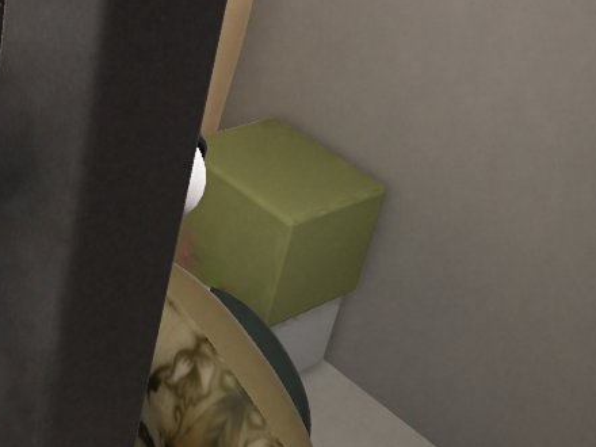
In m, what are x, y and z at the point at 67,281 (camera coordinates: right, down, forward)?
(-0.152, 0.038, 0.714)

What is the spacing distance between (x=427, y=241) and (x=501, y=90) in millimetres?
328

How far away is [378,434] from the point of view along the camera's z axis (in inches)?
83.74

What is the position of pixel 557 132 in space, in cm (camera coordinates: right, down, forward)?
(41.6, -14.7, 179.7)

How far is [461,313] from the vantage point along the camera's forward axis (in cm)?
201.6

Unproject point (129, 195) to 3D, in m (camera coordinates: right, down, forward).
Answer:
(-0.110, -0.018, 0.714)

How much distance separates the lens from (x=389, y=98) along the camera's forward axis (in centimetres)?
200.8

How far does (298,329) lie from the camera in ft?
6.962

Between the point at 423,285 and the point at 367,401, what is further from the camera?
the point at 367,401

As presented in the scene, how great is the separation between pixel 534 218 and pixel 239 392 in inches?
26.11

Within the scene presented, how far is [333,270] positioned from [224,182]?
0.904ft

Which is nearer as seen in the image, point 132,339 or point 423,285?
point 132,339

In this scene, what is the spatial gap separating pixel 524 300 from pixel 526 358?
0.108m

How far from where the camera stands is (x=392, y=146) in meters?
2.030

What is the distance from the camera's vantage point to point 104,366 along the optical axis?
2.597ft

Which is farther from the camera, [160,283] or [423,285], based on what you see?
[423,285]

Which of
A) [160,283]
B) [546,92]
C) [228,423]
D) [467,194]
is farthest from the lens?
[467,194]

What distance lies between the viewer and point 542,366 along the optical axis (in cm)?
192.5

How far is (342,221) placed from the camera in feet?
6.481

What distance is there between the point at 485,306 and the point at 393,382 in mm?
293

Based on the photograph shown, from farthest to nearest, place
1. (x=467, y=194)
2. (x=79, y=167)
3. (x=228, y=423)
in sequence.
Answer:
(x=467, y=194) > (x=228, y=423) > (x=79, y=167)

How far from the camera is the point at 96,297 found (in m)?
0.744

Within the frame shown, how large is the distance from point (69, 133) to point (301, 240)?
4.104 feet
